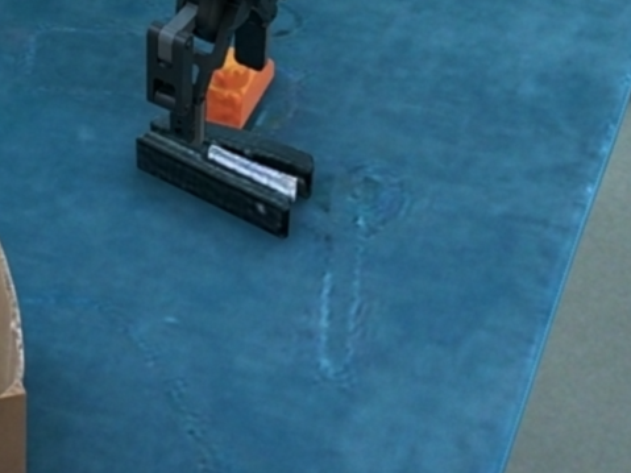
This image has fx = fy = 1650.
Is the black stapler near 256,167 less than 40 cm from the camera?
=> no
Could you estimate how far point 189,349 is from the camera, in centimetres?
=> 101.1 cm
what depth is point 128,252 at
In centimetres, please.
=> 106.3 cm
